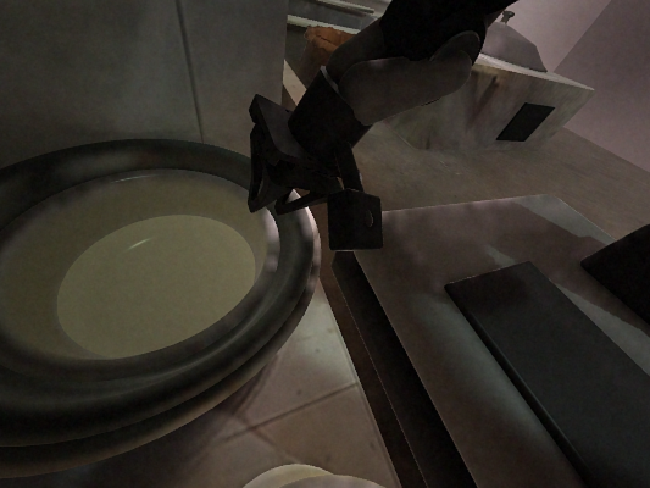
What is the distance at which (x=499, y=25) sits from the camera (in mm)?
1052

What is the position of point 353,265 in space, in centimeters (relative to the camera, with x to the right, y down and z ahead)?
(4.2, 3.3, 34.7)

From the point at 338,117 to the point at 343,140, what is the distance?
0.058 ft

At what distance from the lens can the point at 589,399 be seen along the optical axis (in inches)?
7.56

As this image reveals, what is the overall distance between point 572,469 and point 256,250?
34.3 cm

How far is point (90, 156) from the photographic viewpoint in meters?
0.27

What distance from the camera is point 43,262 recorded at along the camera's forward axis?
0.23 metres

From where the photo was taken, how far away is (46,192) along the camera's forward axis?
0.798 ft

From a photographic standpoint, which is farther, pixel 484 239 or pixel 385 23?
pixel 484 239

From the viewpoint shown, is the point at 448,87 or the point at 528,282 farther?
the point at 528,282

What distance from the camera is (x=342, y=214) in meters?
0.15

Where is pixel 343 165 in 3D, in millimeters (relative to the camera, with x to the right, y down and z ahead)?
(13, -58, 171)

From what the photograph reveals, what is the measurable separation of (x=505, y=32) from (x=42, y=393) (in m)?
1.65

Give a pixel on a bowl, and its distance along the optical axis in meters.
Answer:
(50, 278), 0.230 meters

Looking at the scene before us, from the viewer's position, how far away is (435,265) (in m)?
0.26

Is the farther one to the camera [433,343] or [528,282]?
[528,282]

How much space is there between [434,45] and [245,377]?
251 mm

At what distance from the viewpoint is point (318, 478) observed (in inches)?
4.36
